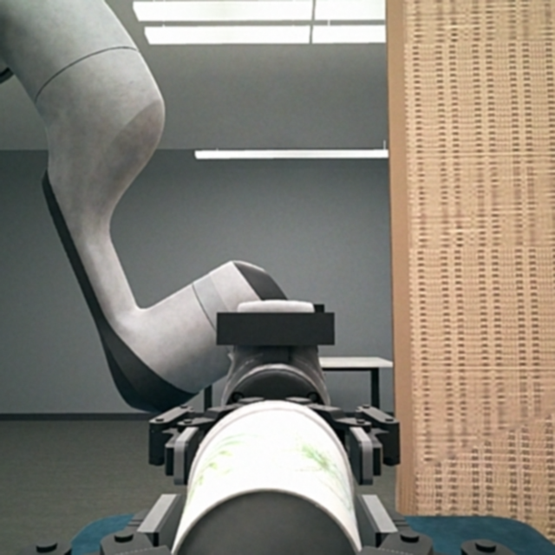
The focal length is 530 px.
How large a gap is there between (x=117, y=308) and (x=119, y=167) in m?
0.128

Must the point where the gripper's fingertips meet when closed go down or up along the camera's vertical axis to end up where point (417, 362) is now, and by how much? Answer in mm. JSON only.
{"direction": "down", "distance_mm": 62}

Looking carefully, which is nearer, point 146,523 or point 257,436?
point 146,523

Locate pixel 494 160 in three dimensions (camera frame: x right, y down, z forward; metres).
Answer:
(0.389, -0.209, 0.954)

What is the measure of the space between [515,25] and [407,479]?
0.838 m

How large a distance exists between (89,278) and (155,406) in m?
0.131

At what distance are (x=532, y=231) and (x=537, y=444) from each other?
0.368 meters

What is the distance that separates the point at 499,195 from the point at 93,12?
0.741 m

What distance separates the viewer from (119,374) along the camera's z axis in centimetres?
48.0

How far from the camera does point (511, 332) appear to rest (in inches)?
36.39

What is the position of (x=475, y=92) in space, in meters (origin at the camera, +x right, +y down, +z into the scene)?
(0.360, -0.336, 0.967)

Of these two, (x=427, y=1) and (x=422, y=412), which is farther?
(x=427, y=1)

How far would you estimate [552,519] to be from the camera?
895mm

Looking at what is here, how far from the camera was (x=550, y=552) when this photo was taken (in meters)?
0.724

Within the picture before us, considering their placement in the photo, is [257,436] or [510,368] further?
[510,368]

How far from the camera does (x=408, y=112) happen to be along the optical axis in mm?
968

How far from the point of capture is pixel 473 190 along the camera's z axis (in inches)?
37.42

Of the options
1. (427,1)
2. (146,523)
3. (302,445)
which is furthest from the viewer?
(427,1)

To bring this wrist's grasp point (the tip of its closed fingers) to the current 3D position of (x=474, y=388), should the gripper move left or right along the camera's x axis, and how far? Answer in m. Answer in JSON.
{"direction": "right", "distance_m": 0.344}

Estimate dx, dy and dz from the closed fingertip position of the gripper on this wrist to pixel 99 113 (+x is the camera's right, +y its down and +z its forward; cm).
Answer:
(-15.0, -22.7, 27.3)

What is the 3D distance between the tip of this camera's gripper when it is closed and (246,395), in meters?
0.195

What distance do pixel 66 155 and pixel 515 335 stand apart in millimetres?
781

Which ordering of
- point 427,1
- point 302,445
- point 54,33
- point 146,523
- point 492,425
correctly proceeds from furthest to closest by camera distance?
point 427,1 > point 492,425 > point 54,33 > point 302,445 > point 146,523

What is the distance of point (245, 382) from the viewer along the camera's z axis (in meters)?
0.379

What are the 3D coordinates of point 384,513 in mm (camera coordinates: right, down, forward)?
(33, 73, 164)

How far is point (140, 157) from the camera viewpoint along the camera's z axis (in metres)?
0.495

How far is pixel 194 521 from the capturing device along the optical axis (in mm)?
137
